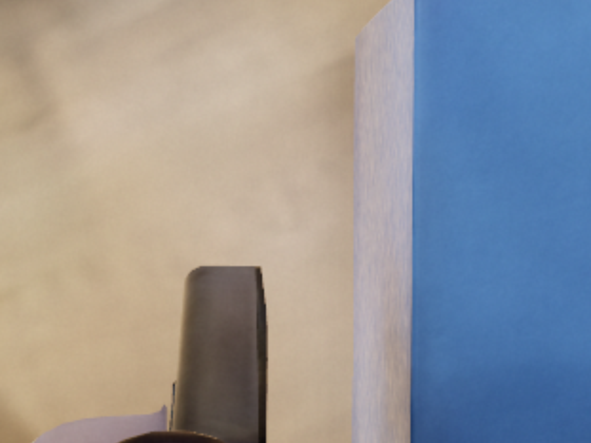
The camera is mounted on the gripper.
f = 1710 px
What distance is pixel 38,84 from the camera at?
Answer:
Pixel 38,84 sits 225 mm from the camera.
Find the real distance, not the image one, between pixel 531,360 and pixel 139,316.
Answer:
Between pixel 531,360 and pixel 139,316, the distance is 84 mm.
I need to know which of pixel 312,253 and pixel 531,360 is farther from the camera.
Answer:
Between pixel 312,253 and pixel 531,360, the greater distance from the camera belongs to pixel 312,253.
